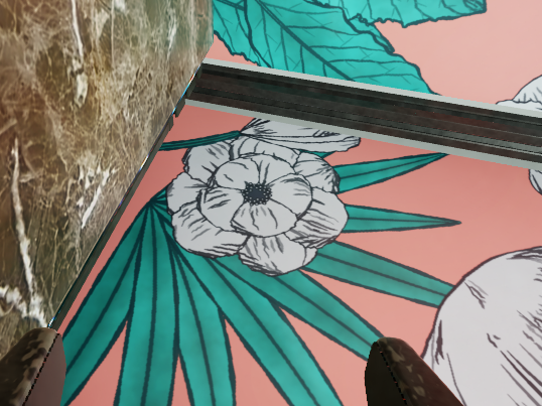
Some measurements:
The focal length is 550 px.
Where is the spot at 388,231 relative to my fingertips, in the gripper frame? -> Right 137 mm / down 217 mm / forward 277 mm.
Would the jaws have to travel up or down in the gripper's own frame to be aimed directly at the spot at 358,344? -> Down.
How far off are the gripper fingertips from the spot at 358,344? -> Approximately 308 mm.
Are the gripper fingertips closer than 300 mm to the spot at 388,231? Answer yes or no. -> No.
